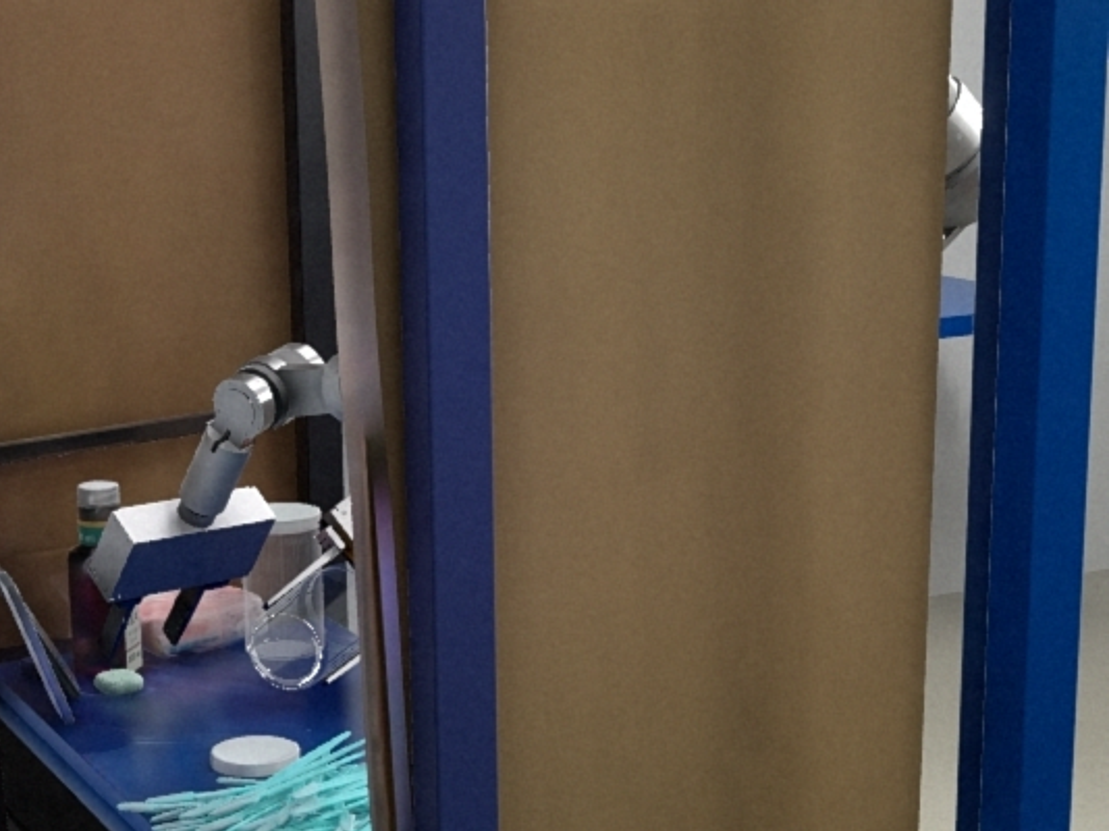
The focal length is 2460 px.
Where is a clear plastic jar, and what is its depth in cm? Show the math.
Position in the image: (283, 649)
Edge pixels: (288, 594), (339, 664)
Size in the image = sqrt((339 - 288)**2 + (664 - 594)**2) = 87 px
Real size ~ 8.1 cm
Distance = focal length * real size / size in the image = 2460 * 8.1 / 87 = 229.0 cm
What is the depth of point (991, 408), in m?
1.607
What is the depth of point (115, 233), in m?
2.596
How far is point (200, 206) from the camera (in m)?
2.628
